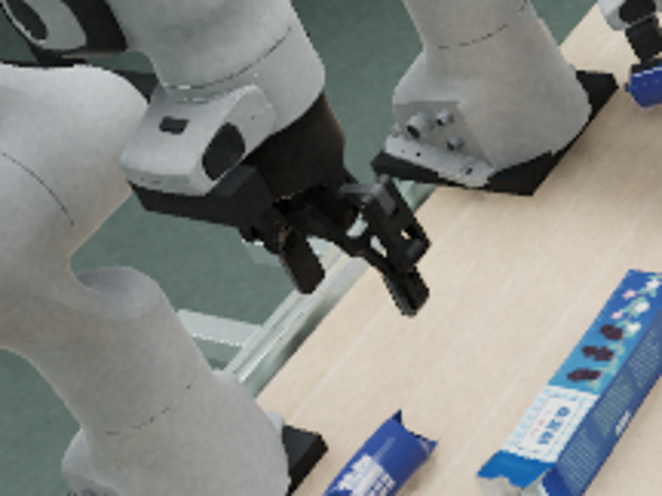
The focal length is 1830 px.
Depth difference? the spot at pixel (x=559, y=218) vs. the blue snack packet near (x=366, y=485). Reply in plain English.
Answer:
The offset in depth of the spot at pixel (x=559, y=218) relative to the blue snack packet near (x=366, y=485) is 0.22 m.
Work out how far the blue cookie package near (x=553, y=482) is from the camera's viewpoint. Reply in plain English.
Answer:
In camera coordinates, the blue cookie package near (x=553, y=482) has a depth of 1.38 m.
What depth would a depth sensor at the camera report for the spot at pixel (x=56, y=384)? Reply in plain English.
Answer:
Relative to the camera, the spot at pixel (x=56, y=384) sits at a depth of 1.44 m.
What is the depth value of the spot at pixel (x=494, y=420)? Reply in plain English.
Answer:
In camera coordinates, the spot at pixel (x=494, y=420) has a depth of 1.52 m.
